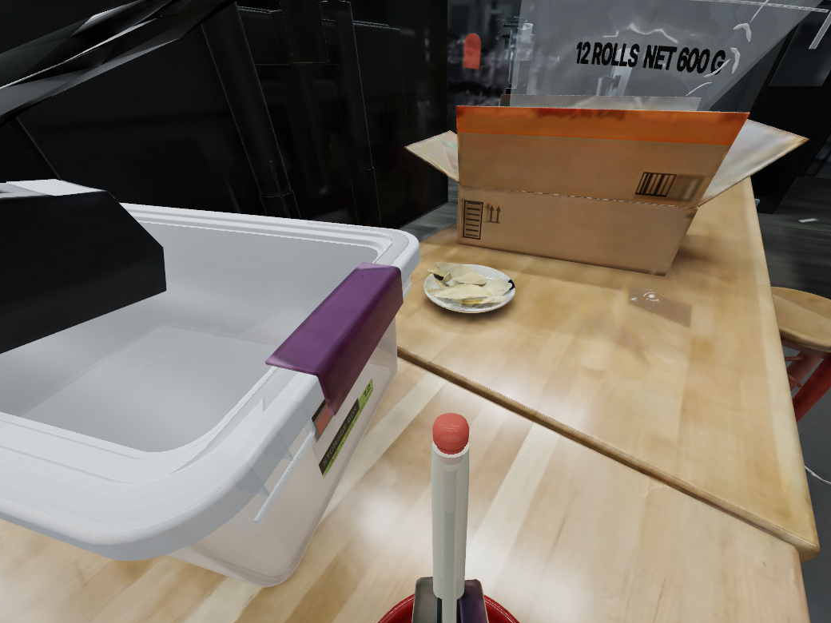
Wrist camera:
Q1. am I lined up on the plastic storage box at pixel column 260, row 535 to within 0.051 m
A1. nope

Q2. What's the forward offset of the plastic storage box at pixel column 260, row 535 from the fingertips along the tool axis? [m] Roughly is fine. Reply in plain English.
A2. The plastic storage box at pixel column 260, row 535 lies ahead of the gripper tips, along the gripper axis, by 0.09 m.

